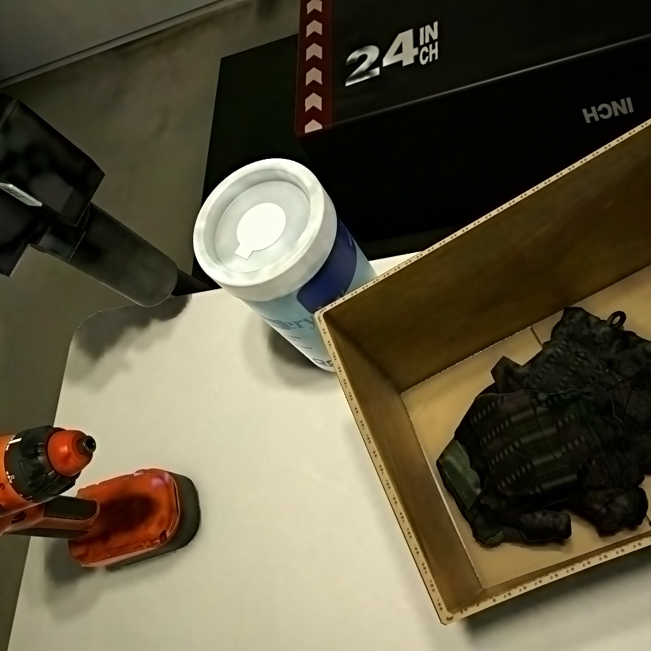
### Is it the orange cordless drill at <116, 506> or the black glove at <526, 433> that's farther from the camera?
The orange cordless drill is the more distant one.

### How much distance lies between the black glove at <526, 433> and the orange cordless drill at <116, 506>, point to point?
Straight line: 14.9 inches.

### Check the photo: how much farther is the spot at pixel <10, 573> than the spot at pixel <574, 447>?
Approximately 50.9 inches.

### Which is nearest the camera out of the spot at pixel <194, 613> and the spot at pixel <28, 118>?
The spot at pixel <28, 118> is closest.

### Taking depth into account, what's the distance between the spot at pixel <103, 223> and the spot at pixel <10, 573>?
Estimated: 63.4 inches.

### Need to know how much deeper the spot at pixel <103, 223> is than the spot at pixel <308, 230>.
That's about 6.5 inches.

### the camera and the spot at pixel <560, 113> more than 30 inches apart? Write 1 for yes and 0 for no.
1

